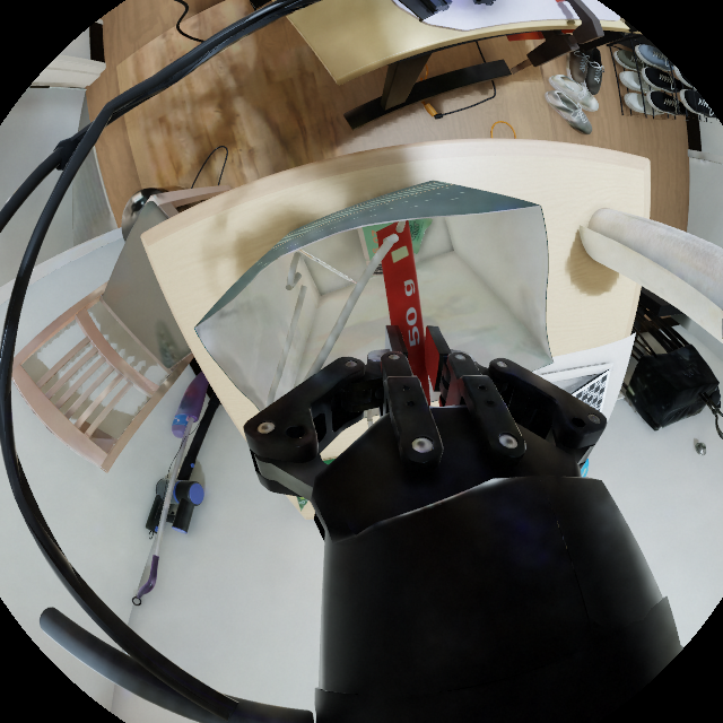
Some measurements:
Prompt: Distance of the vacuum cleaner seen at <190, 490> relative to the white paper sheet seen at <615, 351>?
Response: 135.9 centimetres

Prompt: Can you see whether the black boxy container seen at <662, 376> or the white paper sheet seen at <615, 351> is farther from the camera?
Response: the black boxy container

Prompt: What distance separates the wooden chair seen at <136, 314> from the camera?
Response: 69.7 centimetres

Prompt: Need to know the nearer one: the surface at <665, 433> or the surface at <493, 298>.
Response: the surface at <493, 298>

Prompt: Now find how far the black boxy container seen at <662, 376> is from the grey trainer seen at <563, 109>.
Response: 109.3 centimetres

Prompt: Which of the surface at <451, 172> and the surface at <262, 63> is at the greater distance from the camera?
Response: the surface at <262, 63>

